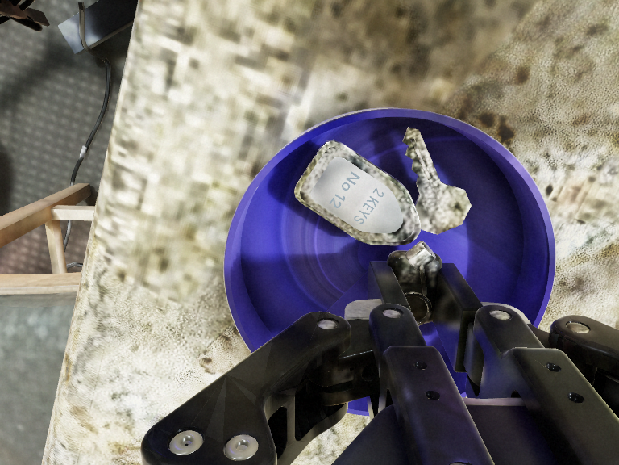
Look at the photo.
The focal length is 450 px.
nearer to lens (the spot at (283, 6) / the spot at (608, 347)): the spot at (608, 347)
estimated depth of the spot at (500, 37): 15.5 cm
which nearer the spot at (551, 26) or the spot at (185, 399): the spot at (551, 26)
